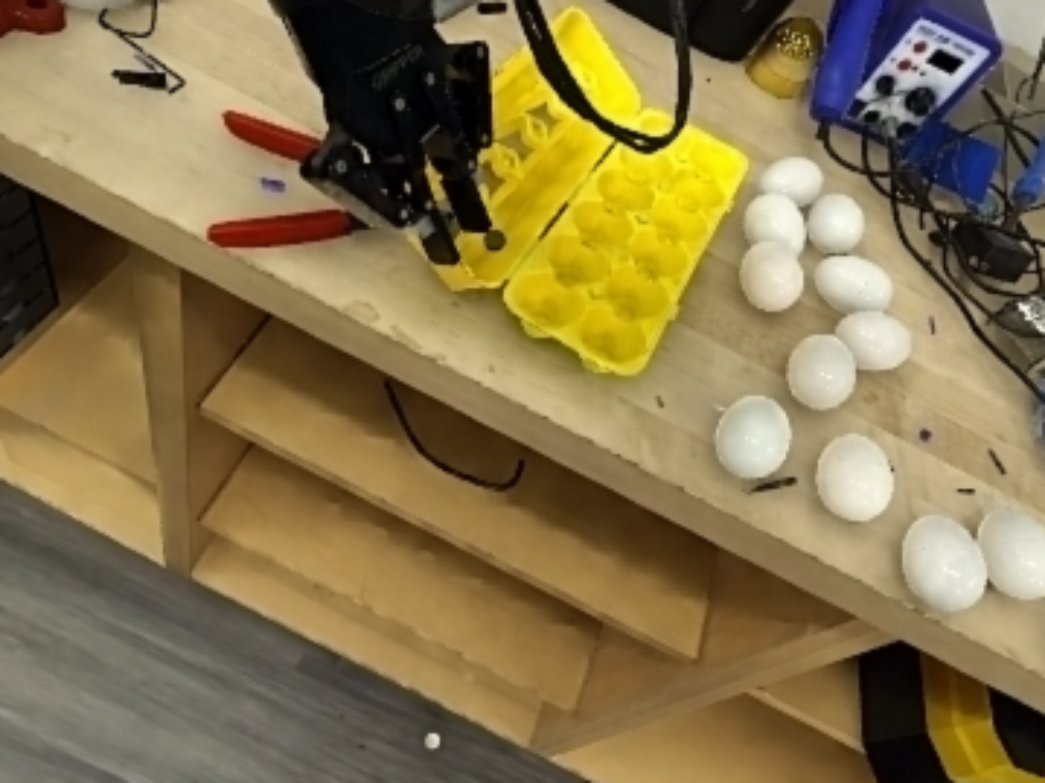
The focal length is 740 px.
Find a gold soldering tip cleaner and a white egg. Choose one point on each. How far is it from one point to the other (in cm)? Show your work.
Gold soldering tip cleaner: at (787, 59), depth: about 77.0 cm
White egg: at (1026, 551), depth: about 48.1 cm
Difference across the image: about 43.7 cm
Depth difference = 77.0 - 48.1 = 28.9 cm
Total distance = sqrt(difference across the image^2 + depth difference^2) = sqrt(43.7^2 + 28.9^2) = 52.4 cm
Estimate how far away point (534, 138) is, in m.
0.54
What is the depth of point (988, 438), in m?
0.59
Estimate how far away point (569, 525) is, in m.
0.79
